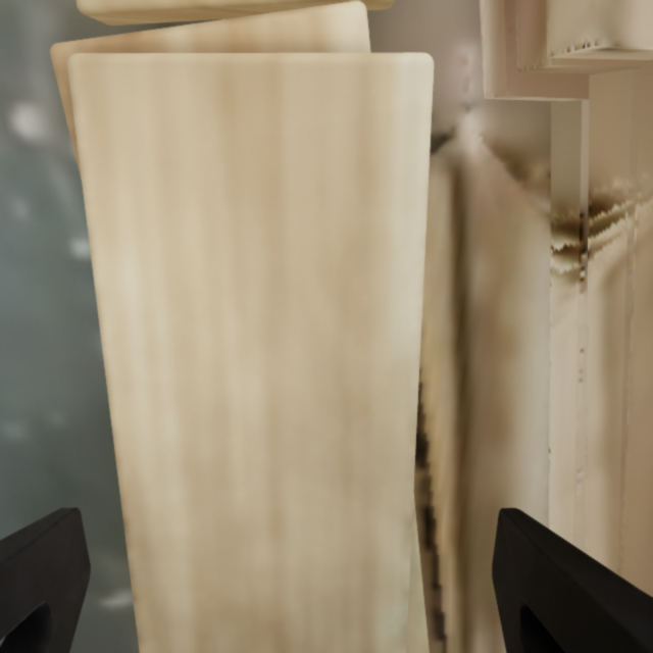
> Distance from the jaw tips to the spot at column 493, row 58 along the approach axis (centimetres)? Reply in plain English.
For the fingertips to be even with the spot at column 493, row 58, the arm must advance 4.0 centimeters.
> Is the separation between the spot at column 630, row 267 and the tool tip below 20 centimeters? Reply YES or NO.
YES.
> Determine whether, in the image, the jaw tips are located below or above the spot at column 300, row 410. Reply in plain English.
In the image, the jaw tips are below the spot at column 300, row 410.
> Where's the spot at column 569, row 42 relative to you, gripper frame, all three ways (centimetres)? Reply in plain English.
Along the gripper's own axes, the spot at column 569, row 42 is offset from the fingertips by 3.7 centimeters right, 7.5 centimeters up and 0.6 centimeters forward.
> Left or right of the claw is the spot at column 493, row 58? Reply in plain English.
The spot at column 493, row 58 lies to the gripper's right.
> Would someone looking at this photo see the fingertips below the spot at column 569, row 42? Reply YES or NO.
YES.
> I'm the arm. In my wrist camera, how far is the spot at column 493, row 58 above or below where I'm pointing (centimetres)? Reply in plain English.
To line the gripper up with the spot at column 493, row 58 in its own frame, it must move 7.3 centimeters up.
